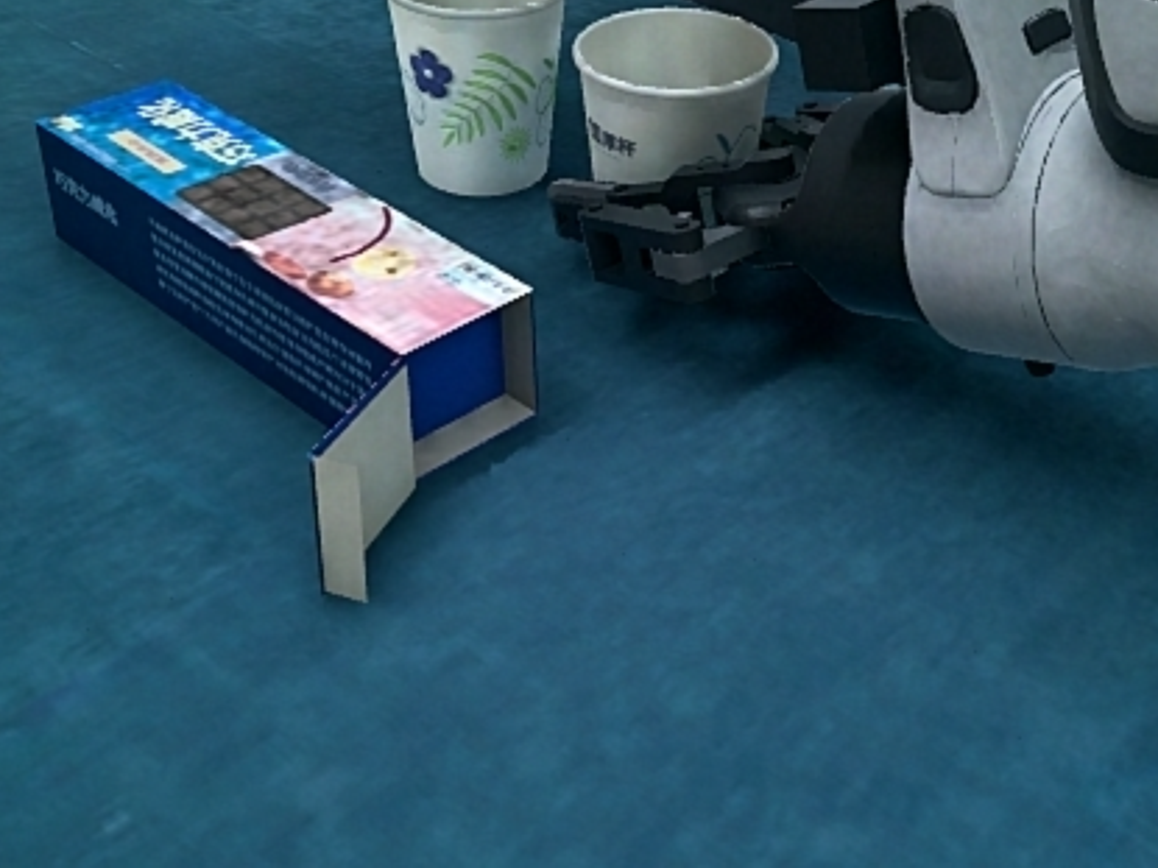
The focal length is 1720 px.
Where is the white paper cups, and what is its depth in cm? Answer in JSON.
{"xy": [673, 115], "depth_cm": 58.4}
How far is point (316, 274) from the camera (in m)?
0.53
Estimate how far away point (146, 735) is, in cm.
43.5
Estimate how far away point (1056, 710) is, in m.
0.46
